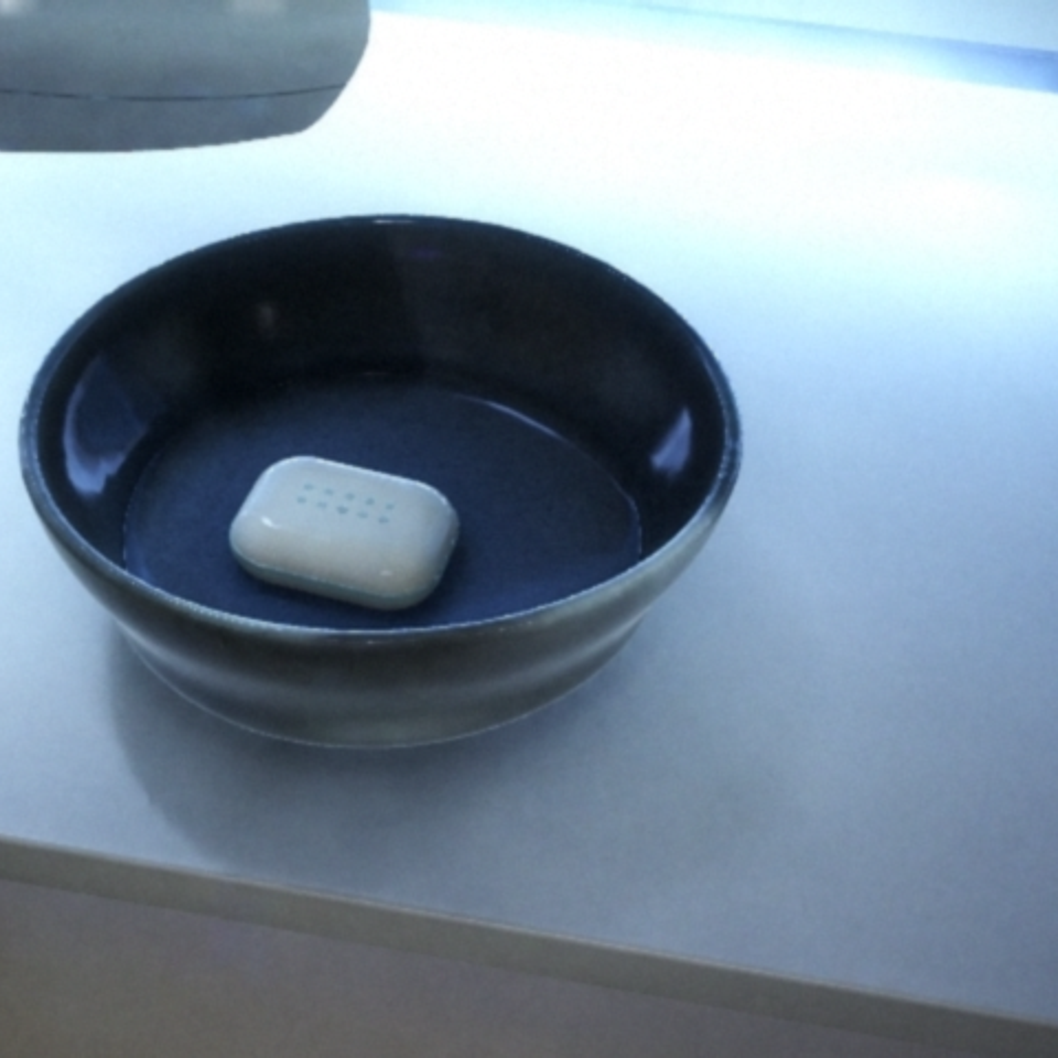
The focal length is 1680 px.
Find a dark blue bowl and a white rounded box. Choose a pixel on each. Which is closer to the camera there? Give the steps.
Dark blue bowl: at (463, 316), depth ≈ 51.3 cm
White rounded box: at (325, 527), depth ≈ 45.9 cm
Depths: 45.9 < 51.3
Closer to the camera: white rounded box
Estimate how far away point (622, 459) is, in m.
0.49
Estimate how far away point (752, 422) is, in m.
0.55
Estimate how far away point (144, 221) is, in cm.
62.3
